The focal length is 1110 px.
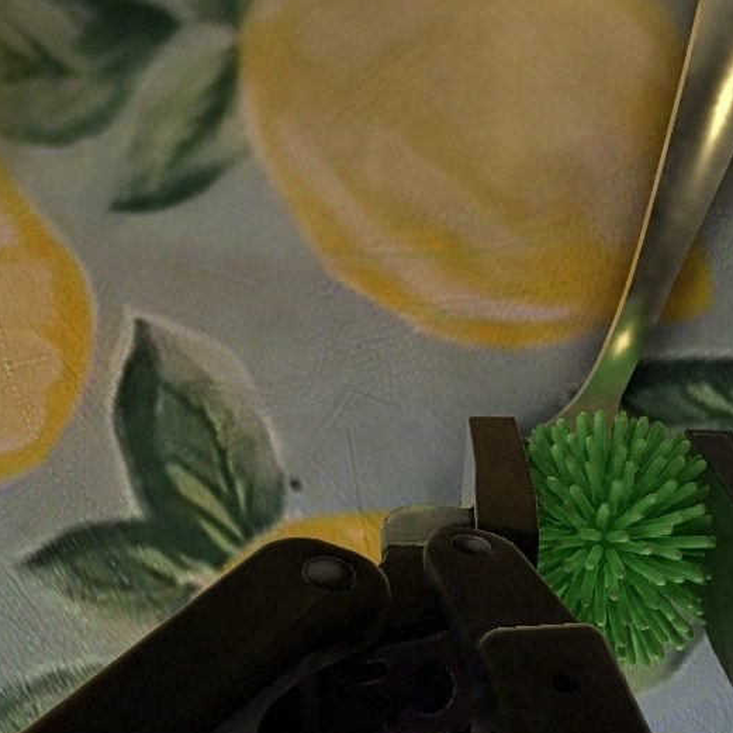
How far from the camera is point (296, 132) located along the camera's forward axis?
0.176m

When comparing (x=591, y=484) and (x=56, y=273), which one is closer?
(x=591, y=484)

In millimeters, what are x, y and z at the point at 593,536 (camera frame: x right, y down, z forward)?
(30, 23, 148)

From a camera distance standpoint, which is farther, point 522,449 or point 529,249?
point 529,249

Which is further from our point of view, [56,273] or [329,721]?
[56,273]

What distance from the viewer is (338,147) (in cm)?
17.6

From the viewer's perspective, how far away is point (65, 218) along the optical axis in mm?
181

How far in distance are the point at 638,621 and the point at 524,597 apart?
0.136ft

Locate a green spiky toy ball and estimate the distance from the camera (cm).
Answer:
(630, 553), 15.4 cm

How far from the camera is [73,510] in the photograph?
198 millimetres

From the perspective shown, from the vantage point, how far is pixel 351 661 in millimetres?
116

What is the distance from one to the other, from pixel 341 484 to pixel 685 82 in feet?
0.289

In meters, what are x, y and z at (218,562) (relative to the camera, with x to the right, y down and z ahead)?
(-0.027, 0.035, 0.201)

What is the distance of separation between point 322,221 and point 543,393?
0.156ft

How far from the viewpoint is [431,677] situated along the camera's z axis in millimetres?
121

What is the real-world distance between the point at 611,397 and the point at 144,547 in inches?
3.42

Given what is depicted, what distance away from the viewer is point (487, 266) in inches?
7.19

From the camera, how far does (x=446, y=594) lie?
0.379ft
